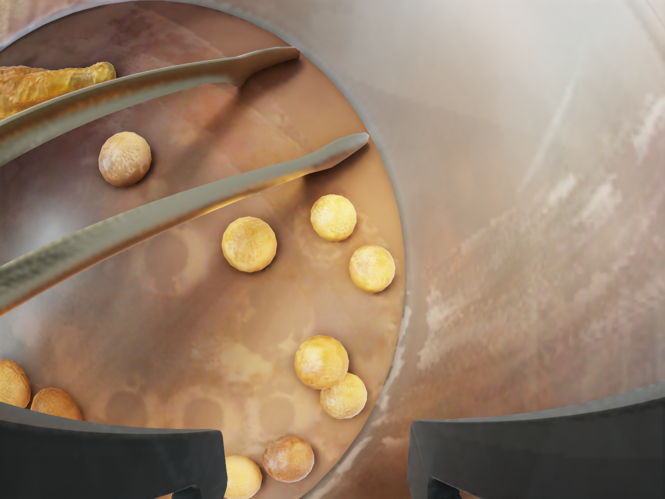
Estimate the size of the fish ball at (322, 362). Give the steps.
True size ≈ 2.6 cm
Endpoints: (297, 350), (345, 374)
Apparent size = √((345 − 297)² + (374 − 350)²) = 54 px
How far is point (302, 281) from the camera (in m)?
0.155
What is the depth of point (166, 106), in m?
0.139
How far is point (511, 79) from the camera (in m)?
0.107
